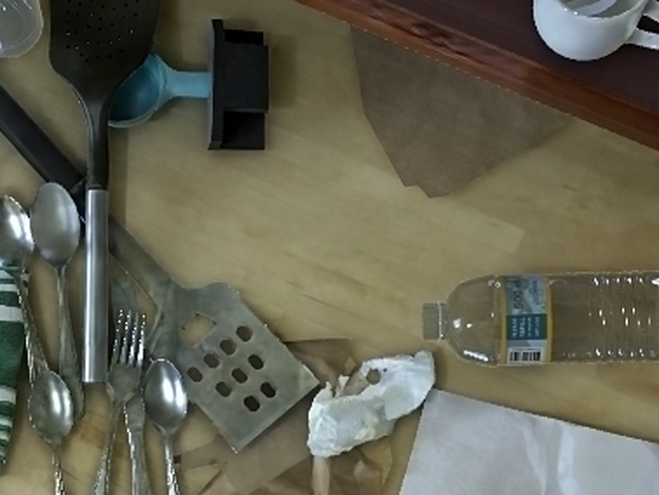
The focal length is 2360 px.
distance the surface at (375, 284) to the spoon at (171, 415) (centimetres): 20
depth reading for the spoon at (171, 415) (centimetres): 186
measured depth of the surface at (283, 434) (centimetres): 185
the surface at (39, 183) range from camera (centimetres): 191
